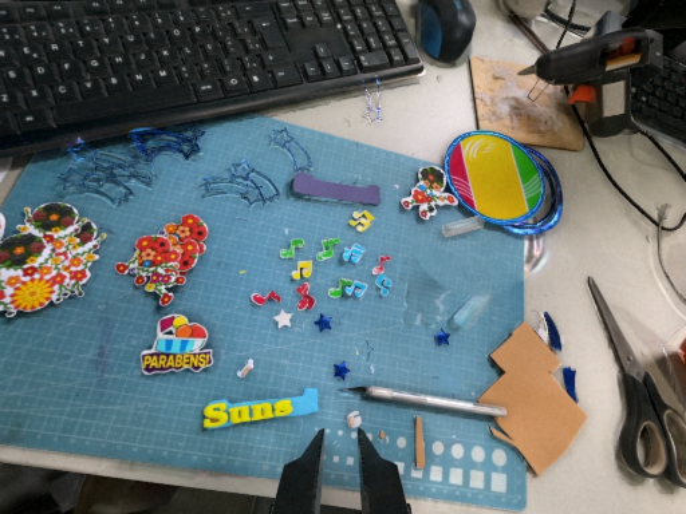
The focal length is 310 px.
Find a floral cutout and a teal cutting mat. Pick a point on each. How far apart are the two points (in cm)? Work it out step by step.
Floral cutout: pixel (62, 218), depth ≈ 23.7 cm
Teal cutting mat: pixel (78, 404), depth ≈ 21.2 cm
Gap across the image ≈ 13.6 cm
Depth gap = 23.7 - 21.2 = 2.5 cm
Straight-line distance = sqrt(gap across the image^2 + depth gap^2) = sqrt(13.6^2 + 2.5^2) = 13.8 cm
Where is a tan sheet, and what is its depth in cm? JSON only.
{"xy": [537, 431], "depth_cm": 26.1}
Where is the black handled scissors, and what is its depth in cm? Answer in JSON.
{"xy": [643, 414], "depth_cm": 27.8}
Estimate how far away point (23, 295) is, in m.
0.218
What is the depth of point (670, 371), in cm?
30.9
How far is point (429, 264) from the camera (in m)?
0.290
